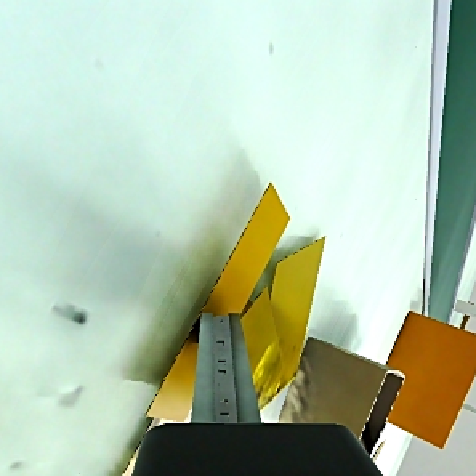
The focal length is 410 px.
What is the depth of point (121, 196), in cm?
10.7
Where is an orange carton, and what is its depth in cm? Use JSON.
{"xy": [433, 414], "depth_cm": 57.7}
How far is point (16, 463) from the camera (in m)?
0.111
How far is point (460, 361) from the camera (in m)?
0.571
